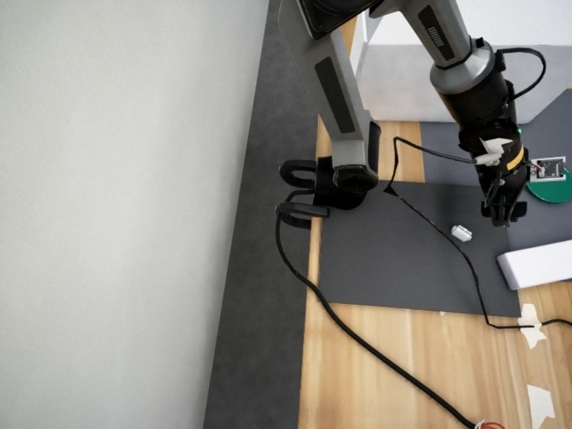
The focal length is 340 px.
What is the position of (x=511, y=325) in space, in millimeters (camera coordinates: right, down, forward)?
(337, 167, 515)

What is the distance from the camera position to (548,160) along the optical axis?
460mm

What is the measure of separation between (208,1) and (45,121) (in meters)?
0.647

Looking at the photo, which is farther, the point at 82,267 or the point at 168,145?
the point at 168,145

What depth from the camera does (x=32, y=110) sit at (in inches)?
12.90

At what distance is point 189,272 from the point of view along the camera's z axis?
84.9cm

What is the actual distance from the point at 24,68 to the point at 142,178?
258mm

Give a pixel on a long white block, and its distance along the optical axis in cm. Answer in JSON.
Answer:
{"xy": [551, 259], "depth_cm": 53.2}

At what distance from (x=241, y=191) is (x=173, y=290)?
737 millimetres

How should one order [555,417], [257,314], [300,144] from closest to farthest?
1. [555,417]
2. [257,314]
3. [300,144]

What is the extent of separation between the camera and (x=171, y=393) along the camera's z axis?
2.583 feet

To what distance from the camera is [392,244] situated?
0.569 m

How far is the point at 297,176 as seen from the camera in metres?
1.457

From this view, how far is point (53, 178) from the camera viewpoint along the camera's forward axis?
363 mm

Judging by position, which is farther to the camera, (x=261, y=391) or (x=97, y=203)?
(x=261, y=391)

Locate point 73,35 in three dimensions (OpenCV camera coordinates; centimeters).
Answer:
(-23.2, -19.5, 37.5)

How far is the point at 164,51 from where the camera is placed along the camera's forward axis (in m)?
0.606

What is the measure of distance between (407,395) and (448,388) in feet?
0.198
